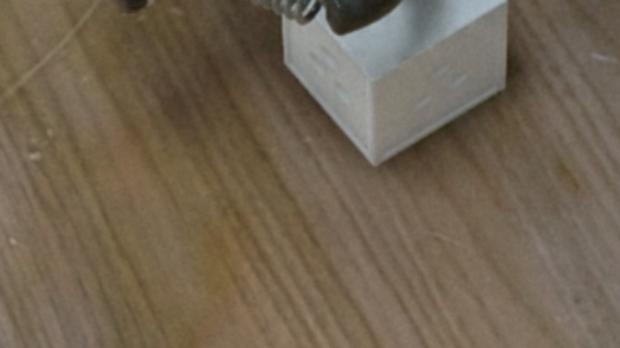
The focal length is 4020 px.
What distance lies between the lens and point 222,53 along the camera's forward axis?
134.6 cm

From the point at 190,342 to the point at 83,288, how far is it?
41mm

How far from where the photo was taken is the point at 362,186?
1.315m

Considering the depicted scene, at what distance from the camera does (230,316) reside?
1.289 m

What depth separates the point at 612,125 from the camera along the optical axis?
4.349 ft

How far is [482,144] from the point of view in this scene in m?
1.323

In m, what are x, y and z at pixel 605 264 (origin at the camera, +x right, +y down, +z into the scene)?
(0.095, 0.029, 1.296)

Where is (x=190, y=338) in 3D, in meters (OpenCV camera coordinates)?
(-0.038, 0.053, 1.285)

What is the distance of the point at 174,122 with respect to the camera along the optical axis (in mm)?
1331

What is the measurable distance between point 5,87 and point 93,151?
4.0cm

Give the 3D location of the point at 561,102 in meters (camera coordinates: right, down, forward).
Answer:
(0.083, -0.024, 1.331)

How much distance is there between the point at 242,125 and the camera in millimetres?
1329

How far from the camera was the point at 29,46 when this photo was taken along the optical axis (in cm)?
134.9

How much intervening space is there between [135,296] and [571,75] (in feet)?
0.544

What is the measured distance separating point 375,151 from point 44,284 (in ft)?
0.381

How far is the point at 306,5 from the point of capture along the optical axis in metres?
1.248
